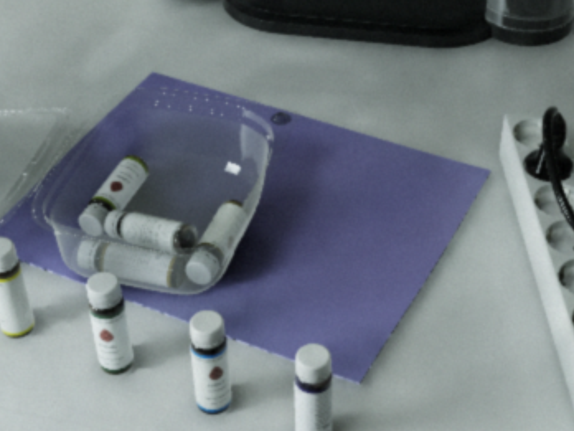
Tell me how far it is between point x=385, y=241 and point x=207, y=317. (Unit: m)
0.211m.

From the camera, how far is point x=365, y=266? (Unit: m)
0.874m.

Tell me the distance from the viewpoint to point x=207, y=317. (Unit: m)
0.730m.

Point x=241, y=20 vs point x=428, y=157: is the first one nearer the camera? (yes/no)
No.

